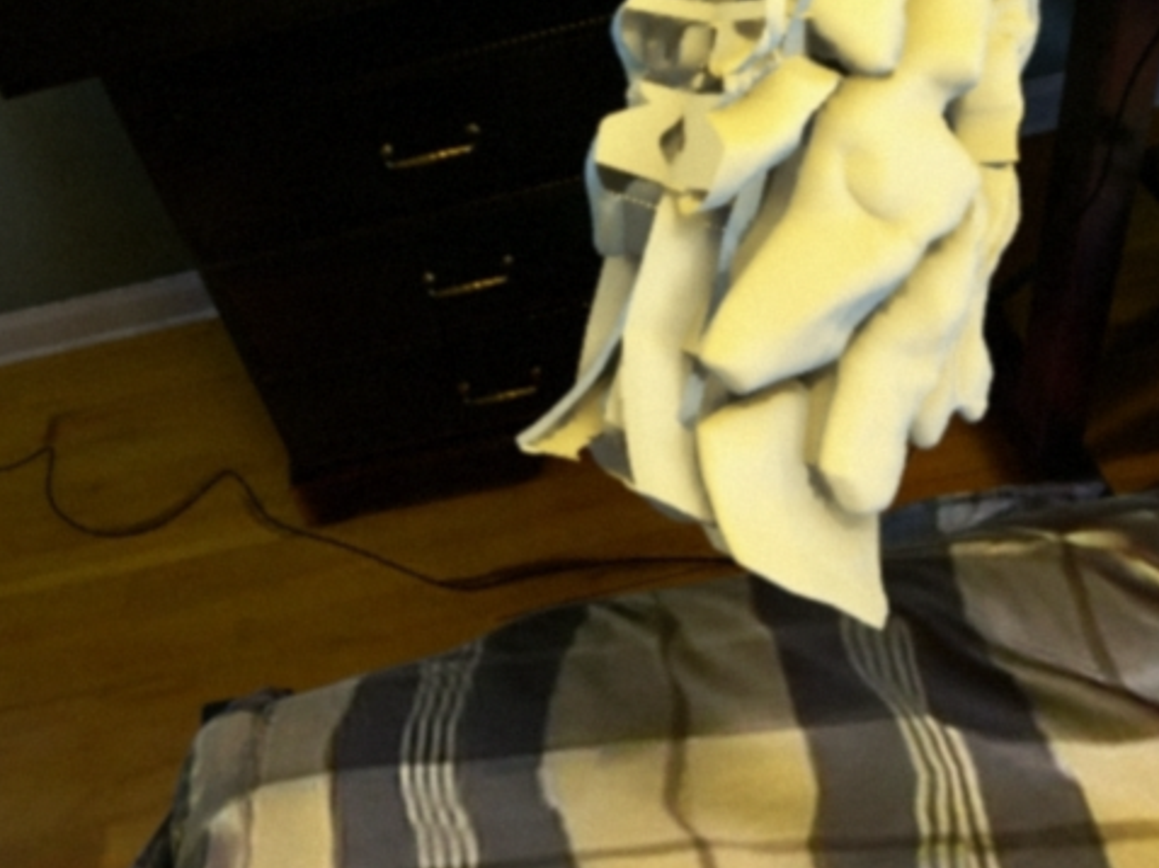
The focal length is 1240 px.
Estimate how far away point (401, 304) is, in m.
1.51
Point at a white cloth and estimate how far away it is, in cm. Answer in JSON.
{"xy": [767, 226], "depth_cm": 42.4}
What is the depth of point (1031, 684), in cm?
81.5
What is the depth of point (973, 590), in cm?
86.3
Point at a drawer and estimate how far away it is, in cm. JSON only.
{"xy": [345, 403], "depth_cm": 162.9}
